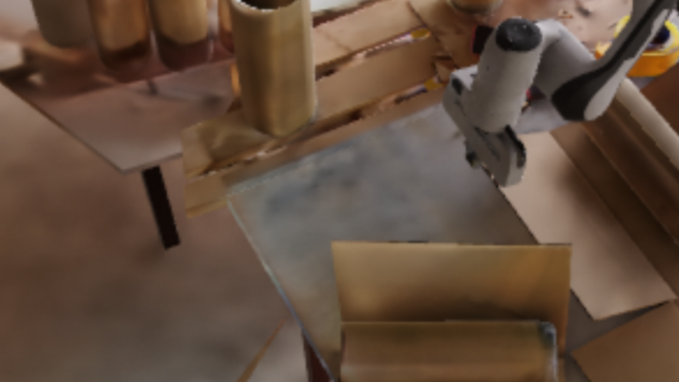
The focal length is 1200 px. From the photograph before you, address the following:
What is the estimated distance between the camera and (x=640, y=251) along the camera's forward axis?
196.5cm

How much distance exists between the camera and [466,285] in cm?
181.9

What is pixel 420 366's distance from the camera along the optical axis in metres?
1.74

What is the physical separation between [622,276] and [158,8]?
1.13 metres

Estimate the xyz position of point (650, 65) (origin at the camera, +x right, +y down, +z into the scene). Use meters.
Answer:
(0.573, -0.232, 2.160)

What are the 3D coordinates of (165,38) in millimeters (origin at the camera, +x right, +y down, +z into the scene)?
(-361, -321, 2563)

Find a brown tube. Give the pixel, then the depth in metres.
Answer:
(673, 167), 1.920 metres

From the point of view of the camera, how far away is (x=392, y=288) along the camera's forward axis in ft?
6.00

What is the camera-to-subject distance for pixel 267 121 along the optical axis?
6.880 ft

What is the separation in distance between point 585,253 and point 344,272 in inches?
15.63

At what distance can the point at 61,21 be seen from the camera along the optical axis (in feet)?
8.66

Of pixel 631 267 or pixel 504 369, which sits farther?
pixel 631 267

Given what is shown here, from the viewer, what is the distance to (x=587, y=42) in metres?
2.24

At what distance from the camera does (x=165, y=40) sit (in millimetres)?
2571

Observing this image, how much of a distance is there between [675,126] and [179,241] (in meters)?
1.32

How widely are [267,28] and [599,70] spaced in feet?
1.72
